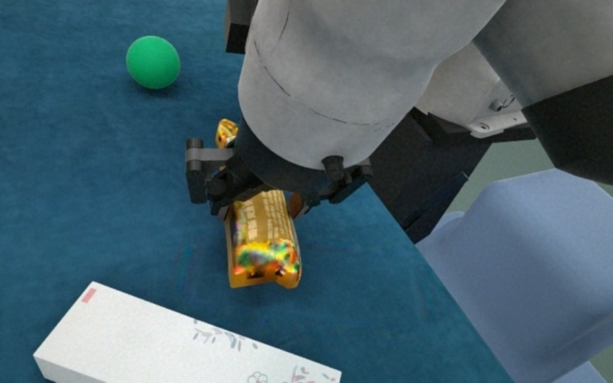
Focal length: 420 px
Q1. Does a 2.9 cm opening suffice to grasp the green ball at (152, 57) across its width?
[A] Yes
[B] No
A1. B

Q2. What's the range from the camera to the green ball at (152, 57)?
[A] 50 cm
[B] 14 cm
[C] 33 cm
[D] 21 cm
A2. A

